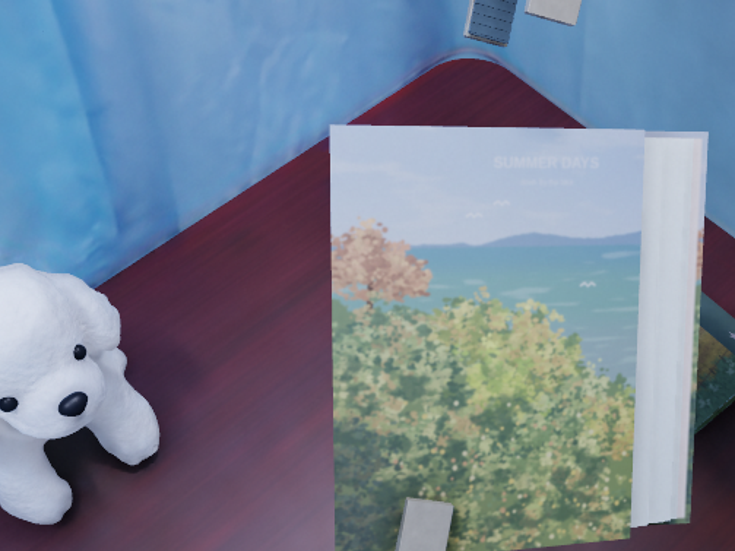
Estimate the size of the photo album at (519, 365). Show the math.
True size ≈ 18.2 cm
Edges: (519, 127), (519, 549)
Apparent size = 549 - 127 = 422 px
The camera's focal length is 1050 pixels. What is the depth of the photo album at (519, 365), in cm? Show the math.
Distance = focal length · true size / apparent size = 1050 · 18.2 / 422 = 45.3 cm
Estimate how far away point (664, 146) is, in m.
0.461
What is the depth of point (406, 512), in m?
0.440
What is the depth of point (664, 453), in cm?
48.6
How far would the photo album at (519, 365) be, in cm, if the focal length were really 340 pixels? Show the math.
Distance = focal length · true size / apparent size = 340 · 18.2 / 422 = 14.7 cm
